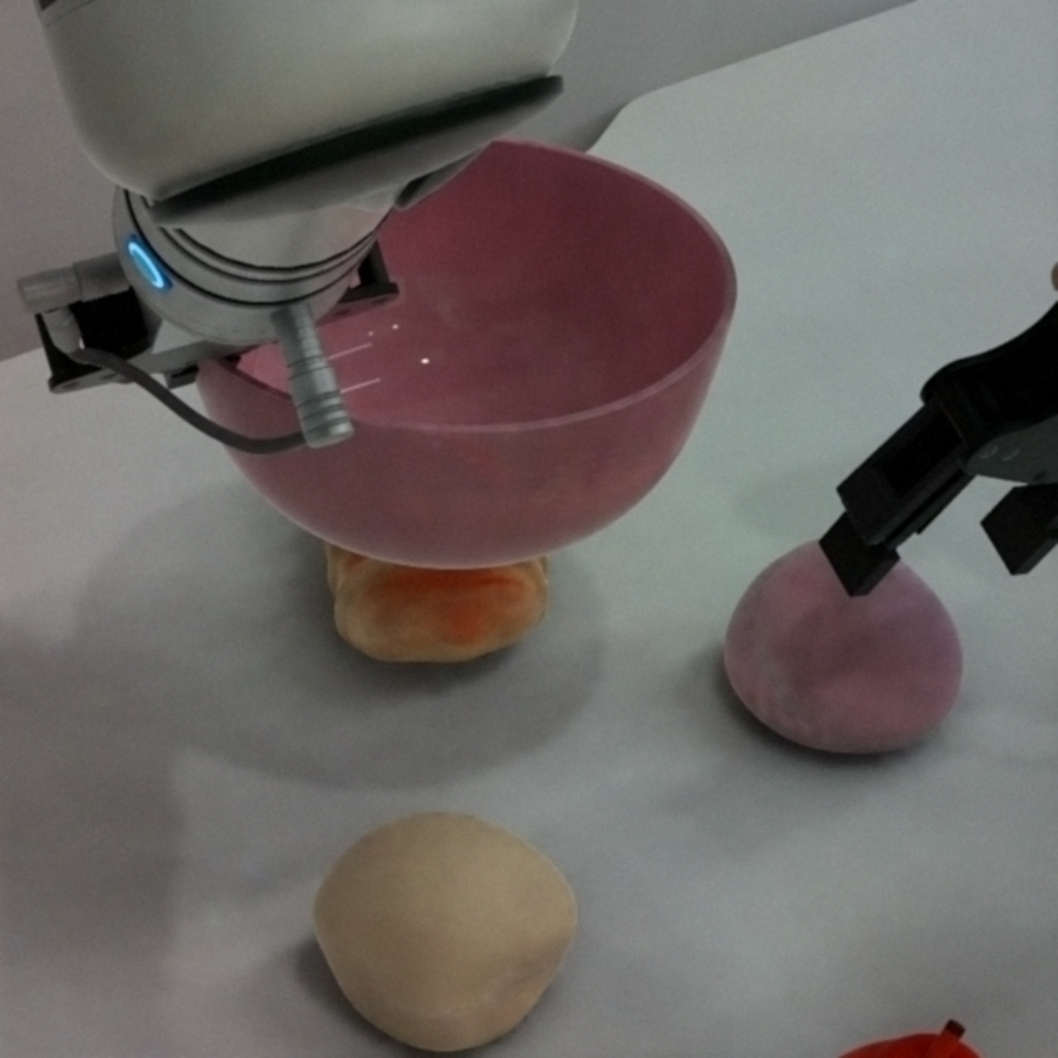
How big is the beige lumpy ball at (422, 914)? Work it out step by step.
Actual size ≈ 6.3 cm
Edges: (337, 858), (541, 994)
Size in the image = √((541 - 337)² + (994 - 858)²) = 245 px
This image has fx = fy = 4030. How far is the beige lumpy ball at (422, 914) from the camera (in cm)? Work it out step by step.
Depth = focal length × actual size / size in the image = 4030 × 6.3 / 245 = 103.6 cm
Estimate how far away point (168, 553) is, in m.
1.214
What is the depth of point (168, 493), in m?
1.240
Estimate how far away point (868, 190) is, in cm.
141.9
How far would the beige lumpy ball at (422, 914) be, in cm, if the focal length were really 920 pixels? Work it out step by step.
Depth = focal length × actual size / size in the image = 920 × 6.3 / 245 = 23.7 cm
